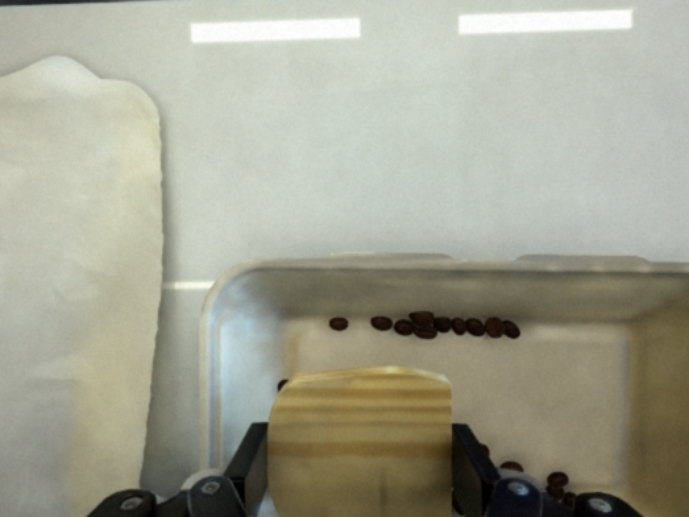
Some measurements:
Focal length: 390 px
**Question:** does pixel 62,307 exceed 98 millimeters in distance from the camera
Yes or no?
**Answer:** Yes

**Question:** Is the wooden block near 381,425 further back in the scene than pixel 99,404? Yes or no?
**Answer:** No

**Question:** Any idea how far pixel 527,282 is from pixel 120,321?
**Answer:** 196 millimeters

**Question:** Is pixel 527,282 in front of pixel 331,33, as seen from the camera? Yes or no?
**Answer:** Yes

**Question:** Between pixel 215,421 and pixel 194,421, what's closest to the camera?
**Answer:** Pixel 215,421

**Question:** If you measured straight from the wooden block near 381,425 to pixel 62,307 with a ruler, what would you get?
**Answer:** 177 millimeters

